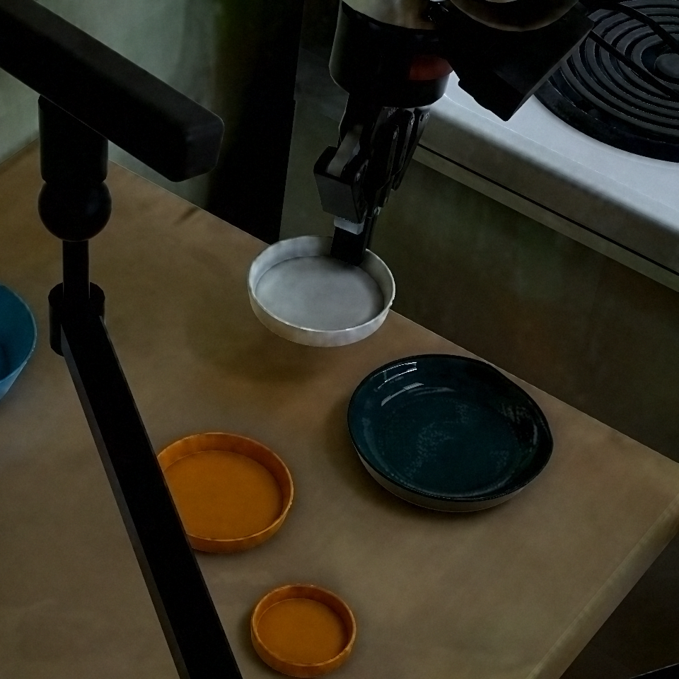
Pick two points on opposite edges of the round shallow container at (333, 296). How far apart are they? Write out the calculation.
Physical size ≈ 9.5 cm
Endpoints: (249, 267), (386, 315)
Size in the image = √((386 − 249)² + (315 − 267)²) = 145 px
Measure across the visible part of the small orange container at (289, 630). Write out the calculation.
Physical size ≈ 5.9 cm
Endpoints: (251, 630), (355, 630)
Size in the image = 355 − 251 = 104 px
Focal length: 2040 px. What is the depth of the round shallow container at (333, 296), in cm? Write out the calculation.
Depth = focal length × physical size / size in the image = 2040 × 9.5 / 145 = 133.7 cm
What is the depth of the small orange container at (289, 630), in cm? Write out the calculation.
Depth = focal length × physical size / size in the image = 2040 × 5.9 / 104 = 115.7 cm
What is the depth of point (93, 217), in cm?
101.6
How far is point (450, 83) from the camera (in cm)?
157.8
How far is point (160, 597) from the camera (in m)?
0.92
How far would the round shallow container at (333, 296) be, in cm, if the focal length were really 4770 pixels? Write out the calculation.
Depth = focal length × physical size / size in the image = 4770 × 9.5 / 145 = 312.5 cm
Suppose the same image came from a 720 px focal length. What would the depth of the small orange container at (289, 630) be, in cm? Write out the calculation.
Depth = focal length × physical size / size in the image = 720 × 5.9 / 104 = 40.8 cm
